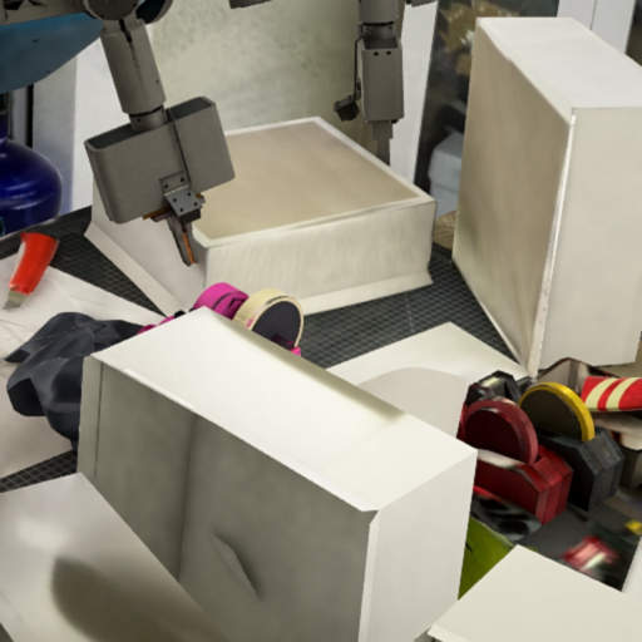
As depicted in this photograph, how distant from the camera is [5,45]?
2.045 m

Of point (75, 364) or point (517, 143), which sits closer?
point (75, 364)

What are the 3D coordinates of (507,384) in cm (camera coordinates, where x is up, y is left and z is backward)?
(-6.3, -18.5, -175.9)

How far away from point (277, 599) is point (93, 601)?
29.4cm

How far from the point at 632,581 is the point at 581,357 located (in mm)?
378

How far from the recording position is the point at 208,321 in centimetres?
131.2

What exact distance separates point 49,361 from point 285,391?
472mm

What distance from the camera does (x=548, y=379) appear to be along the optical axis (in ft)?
5.995

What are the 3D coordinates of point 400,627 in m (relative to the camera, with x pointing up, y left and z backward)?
(-0.211, -0.055, -1.216)

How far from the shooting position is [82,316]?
6.083ft

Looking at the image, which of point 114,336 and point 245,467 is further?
point 114,336

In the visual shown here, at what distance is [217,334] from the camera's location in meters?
1.298

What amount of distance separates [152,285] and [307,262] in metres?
0.178

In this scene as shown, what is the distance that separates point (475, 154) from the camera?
1999 millimetres

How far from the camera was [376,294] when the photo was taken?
2.019 m

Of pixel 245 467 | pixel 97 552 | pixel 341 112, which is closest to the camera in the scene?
pixel 97 552

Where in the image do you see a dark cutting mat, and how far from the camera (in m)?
(443, 299), 2.036 m

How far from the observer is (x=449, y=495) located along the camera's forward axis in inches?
47.08
